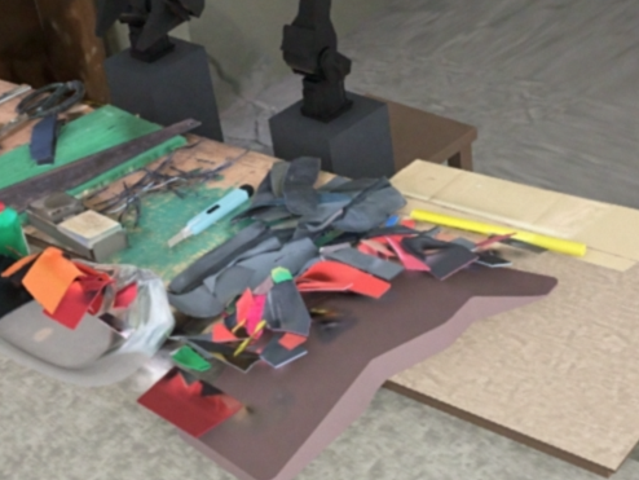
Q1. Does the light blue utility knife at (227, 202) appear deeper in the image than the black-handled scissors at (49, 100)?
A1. no

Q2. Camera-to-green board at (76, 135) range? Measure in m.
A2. ~2.0 m

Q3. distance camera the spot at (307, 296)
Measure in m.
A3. ~1.5 m

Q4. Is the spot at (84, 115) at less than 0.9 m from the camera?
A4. no

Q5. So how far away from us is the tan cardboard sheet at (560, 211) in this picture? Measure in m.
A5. ~1.7 m

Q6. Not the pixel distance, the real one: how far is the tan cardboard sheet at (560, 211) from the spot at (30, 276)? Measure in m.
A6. ~0.7 m

